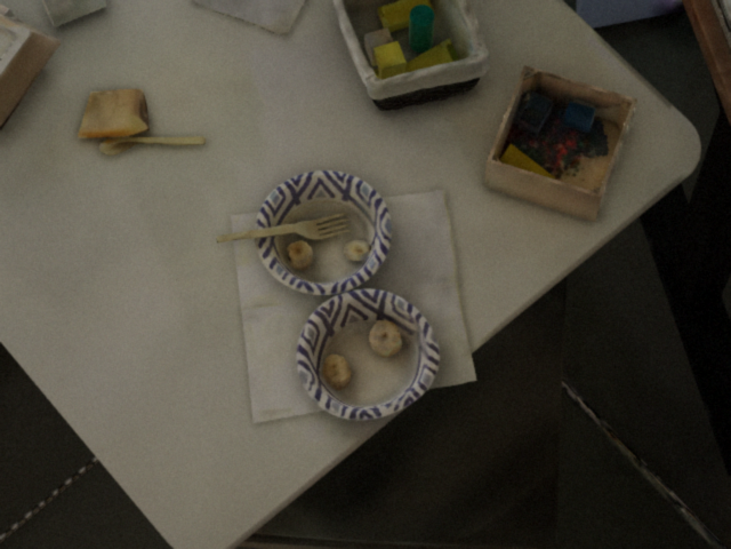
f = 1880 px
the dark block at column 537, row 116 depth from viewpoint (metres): 2.12
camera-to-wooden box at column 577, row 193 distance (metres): 2.06
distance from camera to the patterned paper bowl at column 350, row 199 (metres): 2.10
